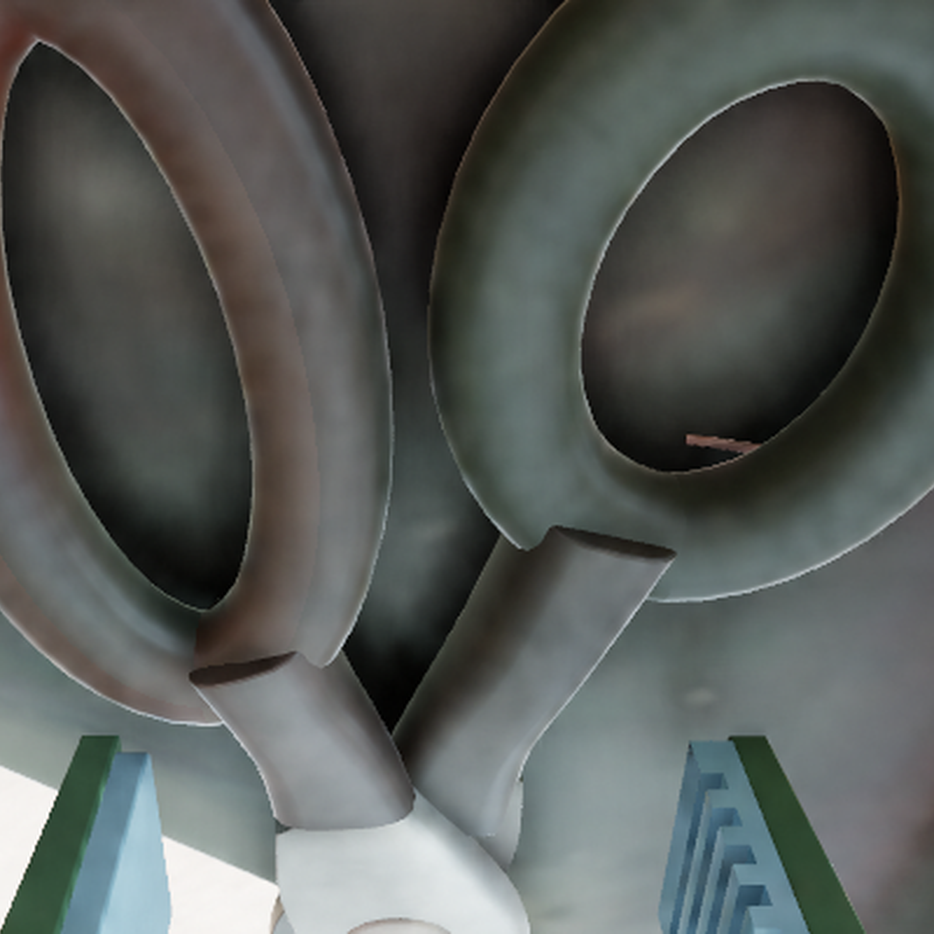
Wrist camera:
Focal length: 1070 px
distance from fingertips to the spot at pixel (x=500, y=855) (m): 0.014
